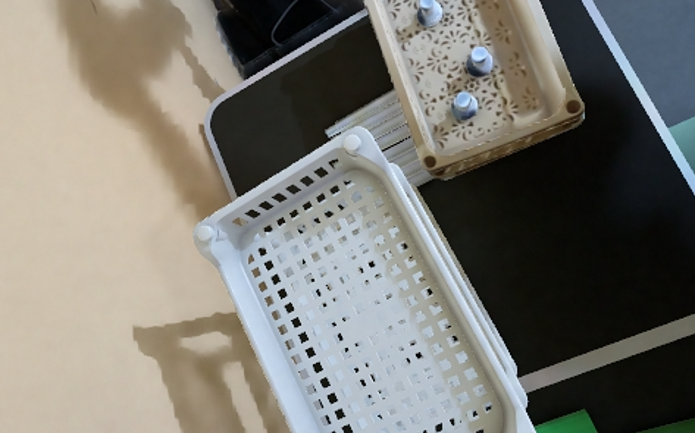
Give me the depth of the white tube at (x=365, y=112). Report lengths in inches. No need to be exact.
About 29 in.

The surface at (x=494, y=113) is further than the white basket tray at (x=259, y=332) by how much in inches? No need to be exact.
About 9 in.

Judge whether the surface at (x=519, y=197) lies more than 20 in away from the camera.
Yes.

